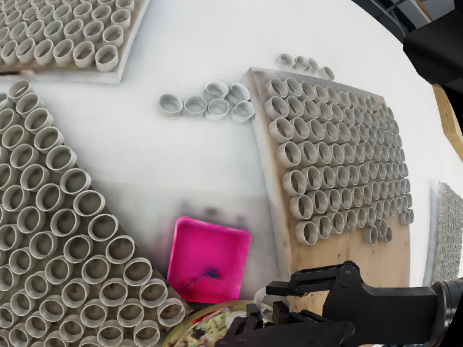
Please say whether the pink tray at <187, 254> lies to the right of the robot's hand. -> no
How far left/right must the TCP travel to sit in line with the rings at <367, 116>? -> right: 27.4 cm
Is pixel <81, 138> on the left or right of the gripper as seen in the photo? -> left
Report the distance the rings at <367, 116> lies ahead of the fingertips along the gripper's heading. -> approx. 16.8 cm
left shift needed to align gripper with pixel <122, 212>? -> yes
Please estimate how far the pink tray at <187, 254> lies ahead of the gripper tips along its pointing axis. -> approx. 11.9 cm
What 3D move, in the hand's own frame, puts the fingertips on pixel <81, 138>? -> left: 21.7 cm, then up: 18.6 cm, then forward: 8.2 cm
